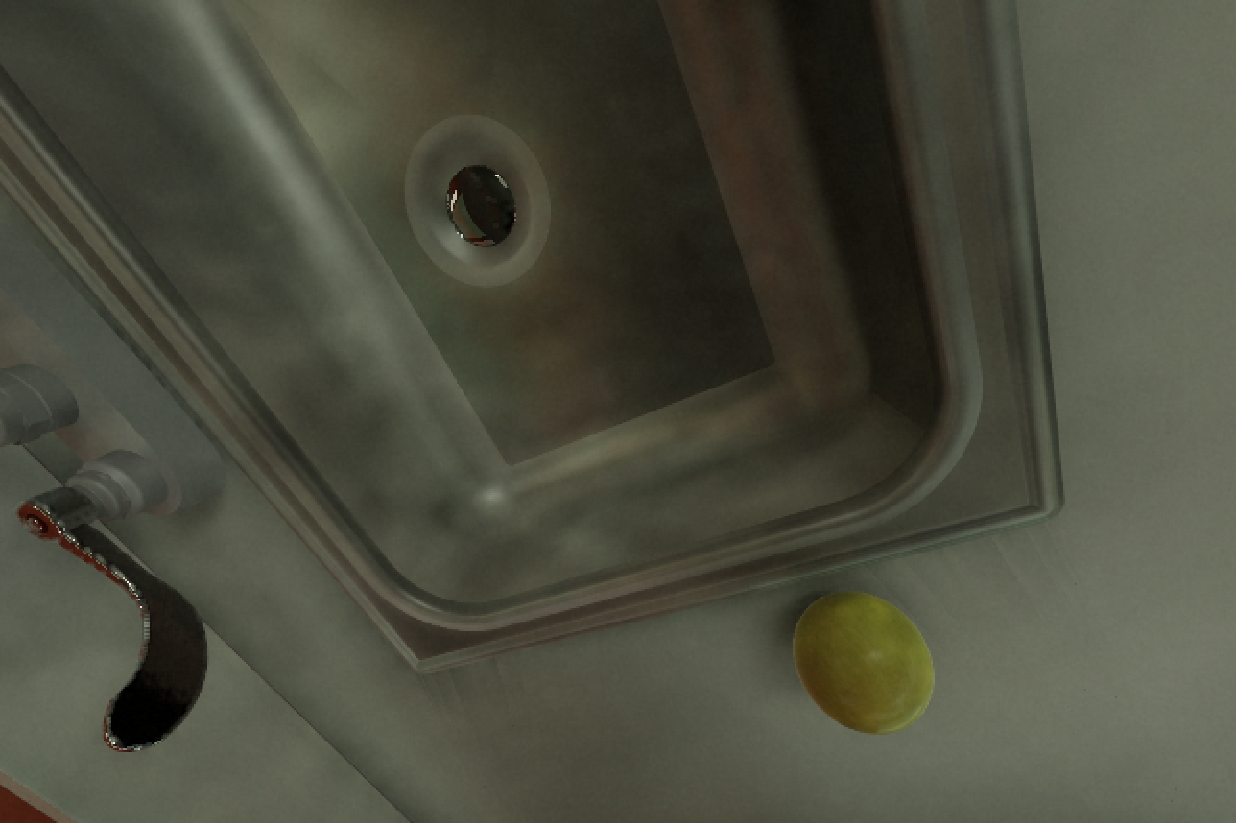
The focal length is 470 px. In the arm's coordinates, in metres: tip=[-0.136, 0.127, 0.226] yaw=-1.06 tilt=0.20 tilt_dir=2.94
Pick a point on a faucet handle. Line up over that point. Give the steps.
Faucet handle: at (166, 658)
Spot straight below the gripper: (652, 403)
Gap right in the image ≈ -0.208 m
Gap up in the image ≈ -0.064 m
Image right, in the arm's axes = (cos(yaw), sin(yaw)) = (cos(-1.06), sin(-1.06)) = (0.489, -0.872)
Image up, in the arm's axes = (-sin(yaw), cos(yaw)) = (0.872, 0.489)
Move = gap right × image right + gap up × image up = -0.208 × (0.489, -0.872) + (-0.064) × (0.872, 0.489) = (-0.158, 0.150) m
Target = tip + move = (-0.136, 0.127) + (-0.158, 0.150) = (-0.294, 0.277) m
Distance to move = √((-0.158)² + 0.150²) = 0.218 m
Lined up to begin with (within 0.02 m)? 0.218 ≥ 0.02, so no
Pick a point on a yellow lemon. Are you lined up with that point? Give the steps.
Yellow lemon: at (853, 680)
Spot straight below the gripper: (652, 403)
Gap right in the image ≈ 0.095 m
Gap up in the image ≈ -0.060 m
Image right, in the arm's axes = (cos(yaw), sin(yaw)) = (cos(-1.06), sin(-1.06)) = (0.489, -0.872)
Image up, in the arm's axes = (-sin(yaw), cos(yaw)) = (0.872, 0.489)
Move = gap right × image right + gap up × image up = 0.095 × (0.489, -0.872) + (-0.060) × (0.872, 0.489) = (-0.006, -0.112) m
Target = tip + move = (-0.136, 0.127) + (-0.006, -0.112) = (-0.142, 0.015) m
Distance to move = √((-0.006)² + (-0.112)²) = 0.112 m
Lined up (within 0.02 m)? 0.112 ≥ 0.02, so no
